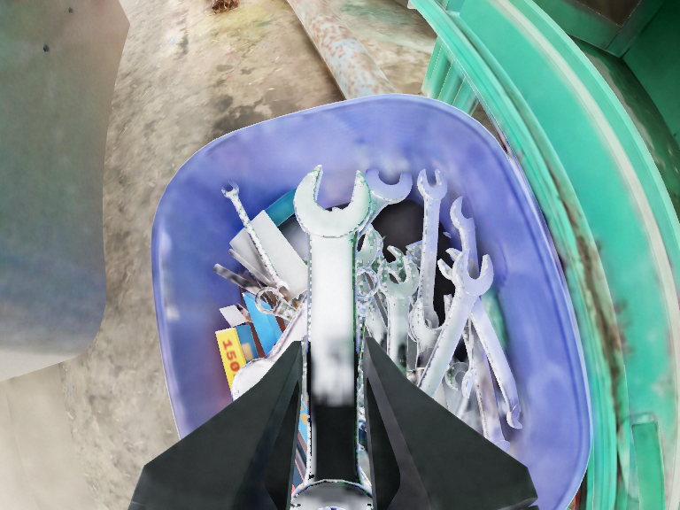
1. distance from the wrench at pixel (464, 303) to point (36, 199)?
Looks like 0.275 meters.
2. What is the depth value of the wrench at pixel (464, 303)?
Approximately 0.177 meters.
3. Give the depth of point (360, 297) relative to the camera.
The depth is 0.170 meters.
